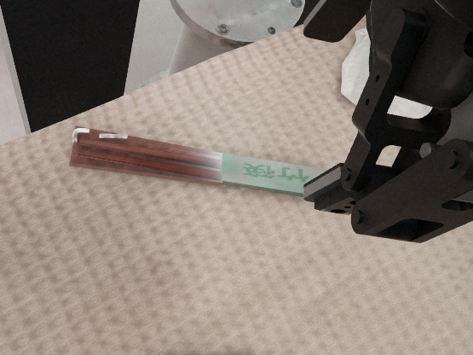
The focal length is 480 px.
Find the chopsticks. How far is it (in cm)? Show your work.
Position in the image: (108, 154)
Edge pixels: (194, 182), (200, 149)
Span in the image = √((200 - 194)² + (182 - 149)²) = 34 px
Actual span ≈ 2.4 cm
Distance from the camera = focal length × actual span / span in the image = 480 × 2.4 / 34 = 33.9 cm
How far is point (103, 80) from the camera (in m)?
0.64
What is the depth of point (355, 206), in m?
0.18
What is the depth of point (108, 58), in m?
0.59
